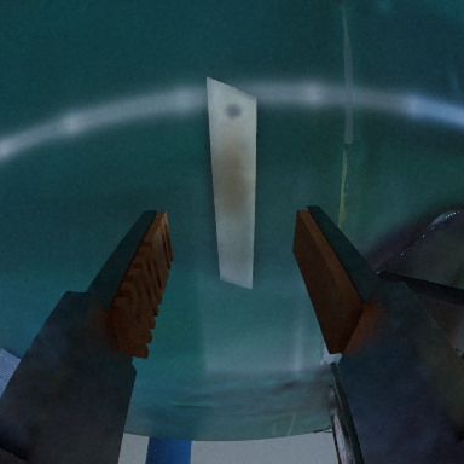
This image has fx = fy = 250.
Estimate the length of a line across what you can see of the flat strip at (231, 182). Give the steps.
Physical size ~ 1.7 cm
Opposite edges: (212, 183), (254, 181)
Size in pixels = sqrt((254 - 212)**2 + (183 - 181)**2) = 42 px
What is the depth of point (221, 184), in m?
0.10
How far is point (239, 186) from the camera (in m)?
0.10
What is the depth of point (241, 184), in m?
0.10
